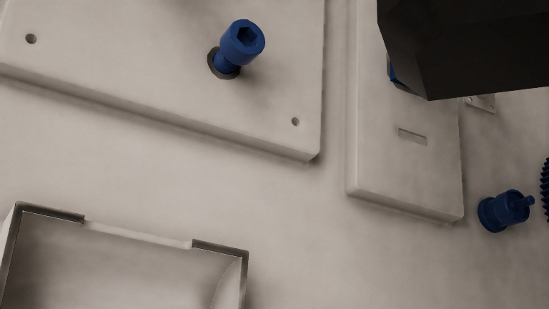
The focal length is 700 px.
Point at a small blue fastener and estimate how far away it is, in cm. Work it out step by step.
Pixel: (241, 51)
Edge pixels: (223, 33), (251, 62)
Size in the image = √((251 - 223)² + (62 - 33)²) = 40 px
Actual size ≈ 1.3 cm
Distance = focal length · actual size / size in the image = 700 · 1.3 / 40 = 22.8 cm
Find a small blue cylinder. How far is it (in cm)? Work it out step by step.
Pixel: (507, 209)
Edge pixels: (479, 219), (534, 200)
Size in the image = √((534 - 479)² + (219 - 200)²) = 58 px
Actual size ≈ 2.3 cm
Distance = focal length · actual size / size in the image = 700 · 2.3 / 58 = 27.8 cm
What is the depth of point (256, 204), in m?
0.233
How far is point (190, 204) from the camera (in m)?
0.221
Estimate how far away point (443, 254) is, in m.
0.266
